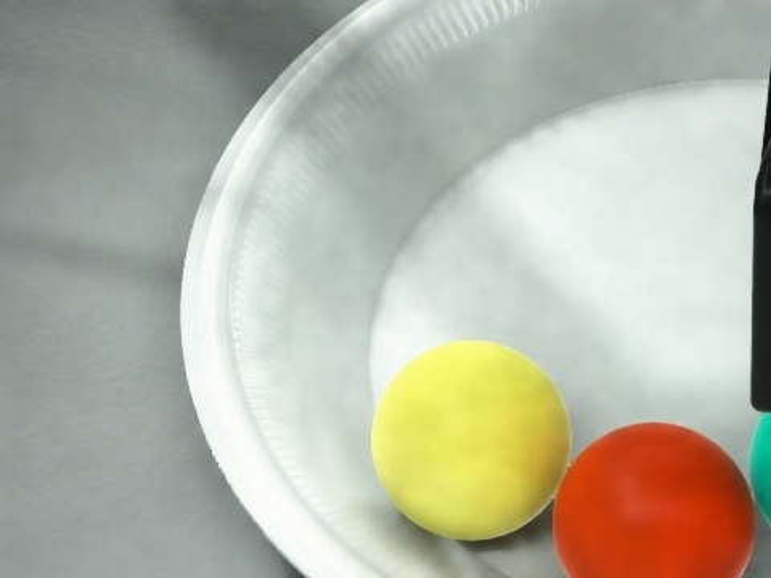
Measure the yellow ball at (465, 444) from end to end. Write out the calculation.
True span: about 3.9 cm
Edges: (400, 510), (541, 369)
Span in the image = sqrt((541 - 400)^2 + (510 - 369)^2) = 199 px
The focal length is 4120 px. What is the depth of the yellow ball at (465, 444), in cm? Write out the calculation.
Distance = focal length * true span / span in the image = 4120 * 3.9 / 199 = 80.7 cm
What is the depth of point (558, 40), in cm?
90.7
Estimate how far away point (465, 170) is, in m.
0.897
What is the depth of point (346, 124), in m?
0.883
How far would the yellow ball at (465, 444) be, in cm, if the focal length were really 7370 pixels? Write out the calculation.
Distance = focal length * true span / span in the image = 7370 * 3.9 / 199 = 144.4 cm
